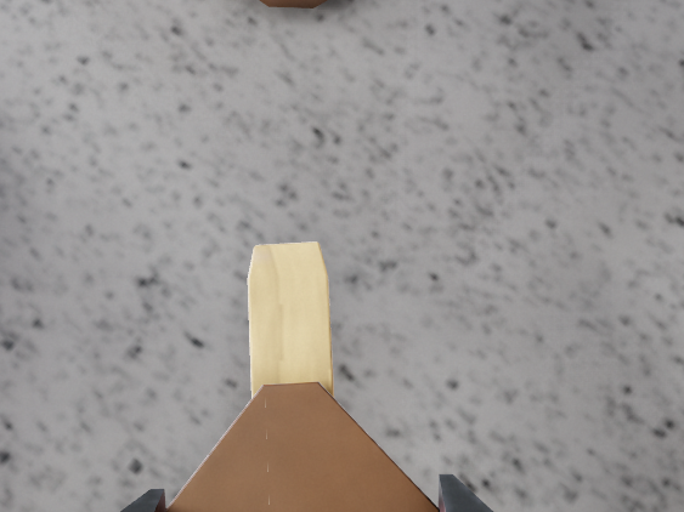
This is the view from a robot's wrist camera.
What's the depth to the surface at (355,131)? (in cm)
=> The distance between the lens and the surface at (355,131) is 16.9 cm.
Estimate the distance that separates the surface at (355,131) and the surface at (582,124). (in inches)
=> The direct distance between the surface at (355,131) and the surface at (582,124) works out to 1.6 in.
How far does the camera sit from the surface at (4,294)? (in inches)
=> The surface at (4,294) appears at a camera distance of 6.5 in.
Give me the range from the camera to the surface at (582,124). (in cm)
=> The surface at (582,124) lies at roughly 16.8 cm from the camera.
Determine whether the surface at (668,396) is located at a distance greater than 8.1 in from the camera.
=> No.
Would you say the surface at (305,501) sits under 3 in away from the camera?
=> No.
